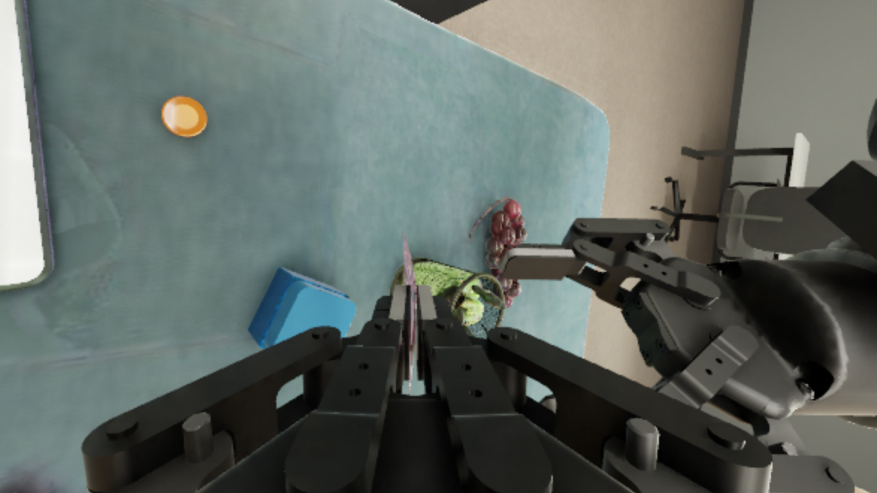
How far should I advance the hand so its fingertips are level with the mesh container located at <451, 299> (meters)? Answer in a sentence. The approach-axis offset between the TCP and the mesh container located at <451, 299> is 0.183 meters.
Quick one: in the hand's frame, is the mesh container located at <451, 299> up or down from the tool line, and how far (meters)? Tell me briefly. It's 0.067 meters down in the gripper's frame.
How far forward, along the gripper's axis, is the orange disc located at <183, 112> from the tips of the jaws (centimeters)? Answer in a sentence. The forward offset of the orange disc located at <183, 112> from the gripper's fingertips along the approach axis is 12.7 centimeters.
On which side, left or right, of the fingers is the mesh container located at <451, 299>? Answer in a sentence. Compared with the jaws, the mesh container located at <451, 299> is off to the right.
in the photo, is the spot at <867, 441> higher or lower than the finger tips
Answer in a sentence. In the photo, the spot at <867, 441> appears lower than the finger tips.
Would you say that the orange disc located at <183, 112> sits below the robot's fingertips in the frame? No.
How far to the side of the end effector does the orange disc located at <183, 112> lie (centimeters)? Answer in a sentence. In the left-right direction, the orange disc located at <183, 112> is displaced from the claw by 17.3 centimeters to the left.
